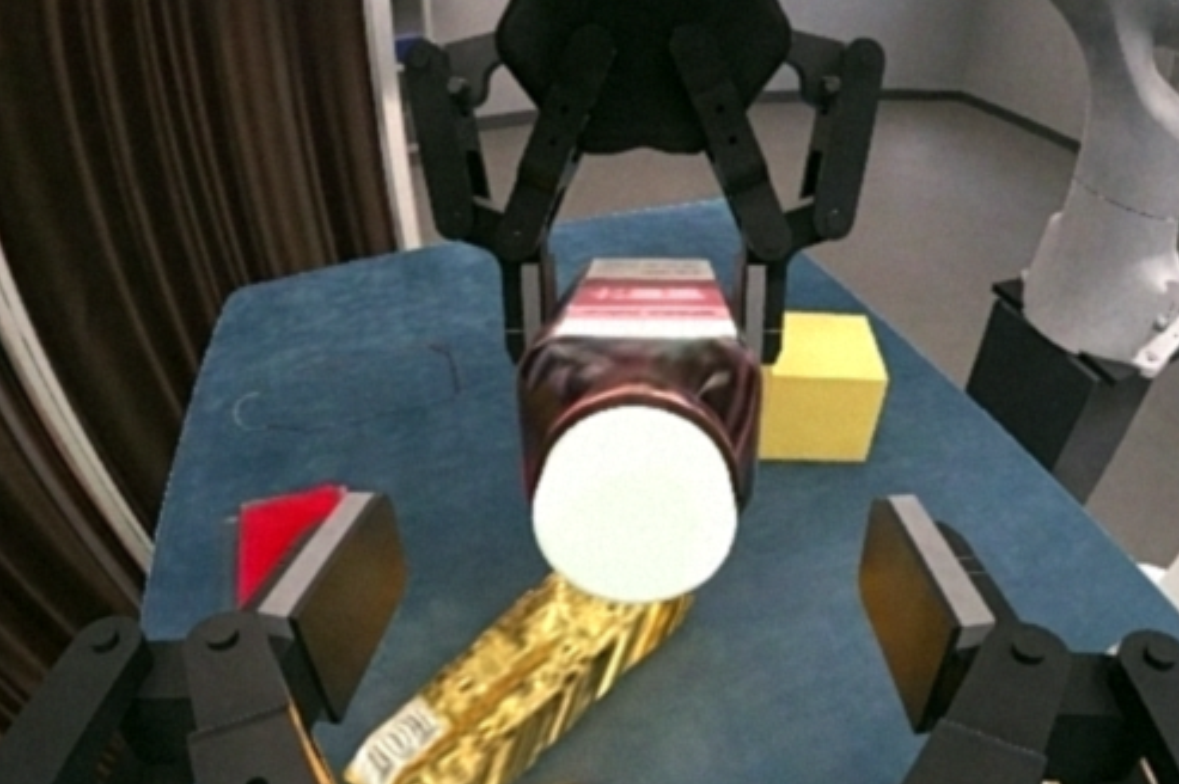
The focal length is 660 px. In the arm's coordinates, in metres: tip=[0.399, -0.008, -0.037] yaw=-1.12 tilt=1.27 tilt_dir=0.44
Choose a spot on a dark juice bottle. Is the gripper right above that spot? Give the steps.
Dark juice bottle: pixel (575, 362)
Going straight down, the gripper lands at: (630, 568)
Error right in the image: about -0.013 m
Error up in the image: about 0.034 m
Image right, in the arm's axes = (cos(yaw), sin(yaw)) = (cos(-1.12), sin(-1.12)) = (0.436, -0.900)
Image up, in the arm's axes = (-sin(yaw), cos(yaw)) = (0.900, 0.436)
Move = error right * image right + error up * image up = -0.013 * (0.436, -0.900) + 0.034 * (0.900, 0.436) = (0.025, 0.027) m
Goal = tip + move = (0.399, -0.008) + (0.025, 0.027) = (0.424, 0.019) m
Distance to move = sqrt(0.025^2 + 0.027^2) = 0.037 m
Lined up (within 0.02 m)? 0.037 >= 0.02, so no
